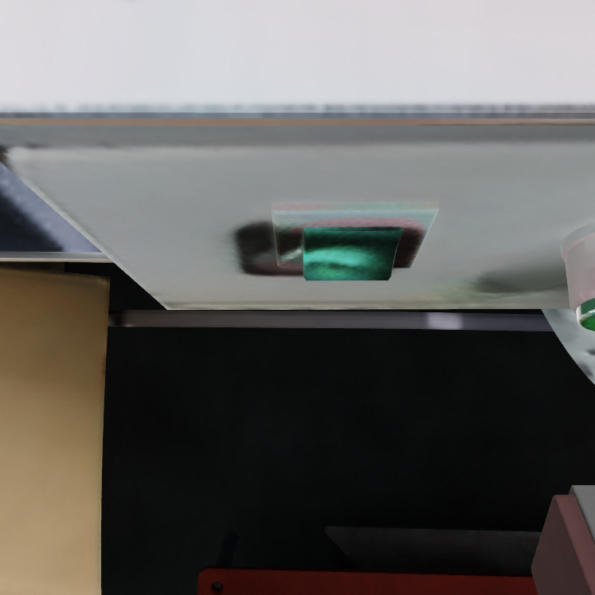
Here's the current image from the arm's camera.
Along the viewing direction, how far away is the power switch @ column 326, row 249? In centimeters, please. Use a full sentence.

Measured from the camera, the power switch @ column 326, row 249 is 13.5 centimeters away.

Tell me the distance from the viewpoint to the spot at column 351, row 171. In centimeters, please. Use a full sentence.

From the lens, the spot at column 351, row 171 is about 11.2 centimeters away.

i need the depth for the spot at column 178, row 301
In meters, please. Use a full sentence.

The spot at column 178, row 301 is at a depth of 0.185 meters.

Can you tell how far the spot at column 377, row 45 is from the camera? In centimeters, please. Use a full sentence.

The distance from the camera to the spot at column 377, row 45 is 9.2 centimeters.

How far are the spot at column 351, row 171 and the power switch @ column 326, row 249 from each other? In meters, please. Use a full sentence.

Between the spot at column 351, row 171 and the power switch @ column 326, row 249, the distance is 0.026 meters.

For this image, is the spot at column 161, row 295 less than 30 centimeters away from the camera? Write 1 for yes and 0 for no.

1

